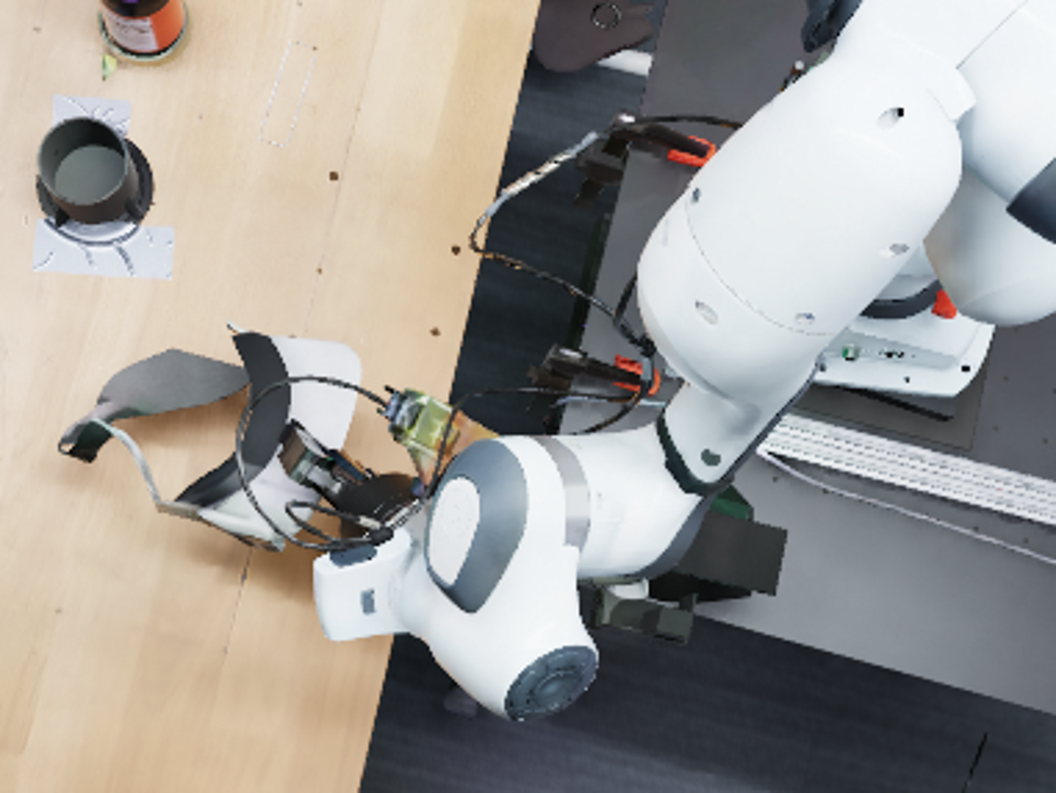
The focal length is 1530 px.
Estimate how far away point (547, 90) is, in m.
2.34
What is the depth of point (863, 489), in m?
1.45
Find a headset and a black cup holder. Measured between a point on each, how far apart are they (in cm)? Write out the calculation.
Headset: pixel (170, 389), depth: about 131.3 cm
Black cup holder: pixel (98, 192), depth: about 139.5 cm
Difference in the image plane: about 20.7 cm
Depth difference = 139.5 - 131.3 = 8.2 cm
Straight-line distance = sqrt(difference in the image plane^2 + depth difference^2) = sqrt(20.7^2 + 8.2^2) = 22.3 cm
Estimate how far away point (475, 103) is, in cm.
143.5
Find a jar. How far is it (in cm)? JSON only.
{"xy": [145, 37], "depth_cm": 135.6}
